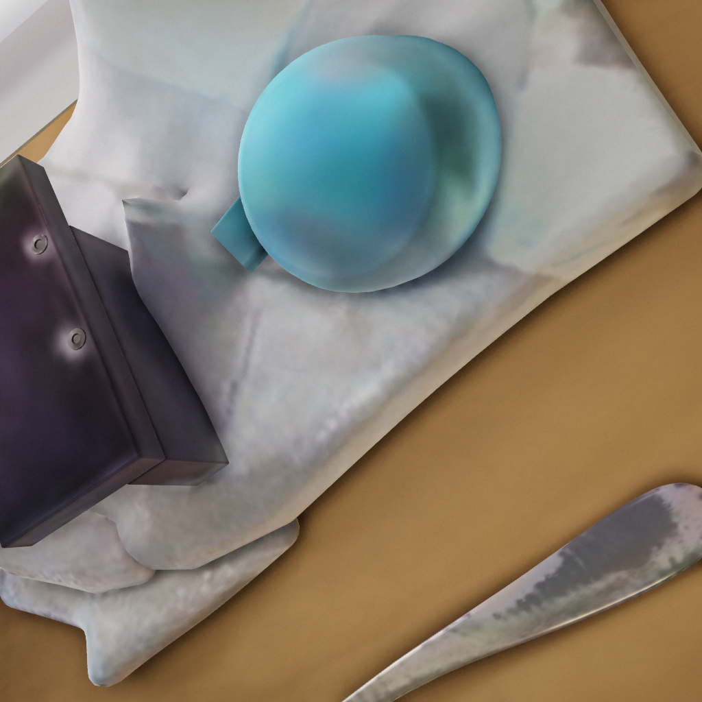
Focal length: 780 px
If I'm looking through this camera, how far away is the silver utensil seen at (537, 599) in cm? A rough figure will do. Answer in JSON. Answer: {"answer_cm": 19}
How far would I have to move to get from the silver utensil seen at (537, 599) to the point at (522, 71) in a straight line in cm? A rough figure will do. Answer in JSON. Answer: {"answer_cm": 13}
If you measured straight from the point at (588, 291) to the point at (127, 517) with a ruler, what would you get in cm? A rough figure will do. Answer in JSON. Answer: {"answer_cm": 14}
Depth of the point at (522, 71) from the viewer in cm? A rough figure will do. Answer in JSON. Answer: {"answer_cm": 20}
